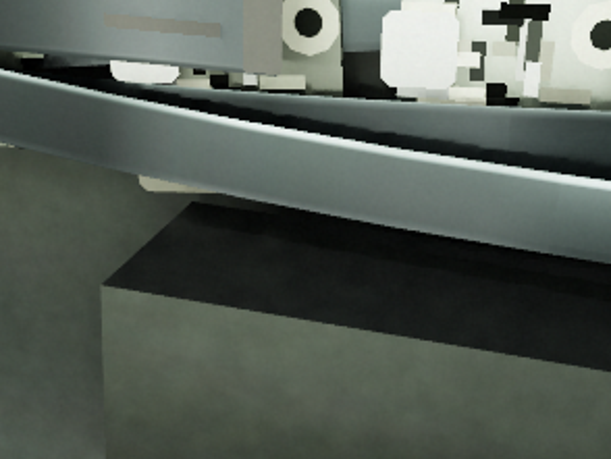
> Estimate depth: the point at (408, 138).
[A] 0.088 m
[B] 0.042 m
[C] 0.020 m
A
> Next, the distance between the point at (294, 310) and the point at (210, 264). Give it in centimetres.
1.1 cm.
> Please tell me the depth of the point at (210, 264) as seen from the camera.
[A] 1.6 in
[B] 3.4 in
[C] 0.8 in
B
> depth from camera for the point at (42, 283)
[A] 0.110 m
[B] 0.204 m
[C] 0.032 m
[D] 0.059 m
A
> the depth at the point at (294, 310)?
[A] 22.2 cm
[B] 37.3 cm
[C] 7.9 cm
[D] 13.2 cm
C
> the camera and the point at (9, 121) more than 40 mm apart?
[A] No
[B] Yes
B
